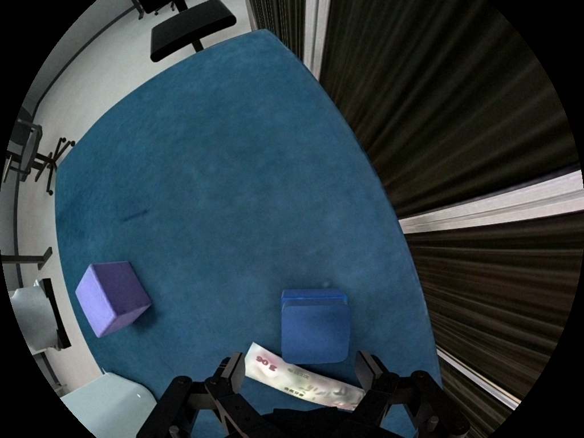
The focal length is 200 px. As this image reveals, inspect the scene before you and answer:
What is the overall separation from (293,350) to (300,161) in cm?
19.5

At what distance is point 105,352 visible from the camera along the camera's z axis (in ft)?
0.644

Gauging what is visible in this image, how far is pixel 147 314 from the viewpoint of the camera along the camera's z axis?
206 mm

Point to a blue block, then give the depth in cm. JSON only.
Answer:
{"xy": [317, 332], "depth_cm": 15.3}

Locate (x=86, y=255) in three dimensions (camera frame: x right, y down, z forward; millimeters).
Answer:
(-353, 62, 216)

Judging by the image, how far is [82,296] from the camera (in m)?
0.138

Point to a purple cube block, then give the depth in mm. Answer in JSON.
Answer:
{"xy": [112, 308], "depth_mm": 140}

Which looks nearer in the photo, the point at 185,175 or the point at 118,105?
the point at 185,175

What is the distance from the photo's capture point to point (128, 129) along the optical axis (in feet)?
0.778

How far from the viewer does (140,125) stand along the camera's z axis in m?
0.237

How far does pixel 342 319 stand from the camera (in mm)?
154

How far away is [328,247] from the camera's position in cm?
21.3

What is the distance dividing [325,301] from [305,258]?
57mm

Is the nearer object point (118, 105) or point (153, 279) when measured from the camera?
point (153, 279)

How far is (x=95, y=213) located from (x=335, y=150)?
15.14 inches

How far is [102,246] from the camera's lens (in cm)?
21.7

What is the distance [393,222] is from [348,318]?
0.123 metres

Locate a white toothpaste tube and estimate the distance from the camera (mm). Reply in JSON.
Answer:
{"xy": [263, 359], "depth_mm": 195}

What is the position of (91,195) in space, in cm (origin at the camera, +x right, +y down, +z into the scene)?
(-34.9, -4.1, 22.7)
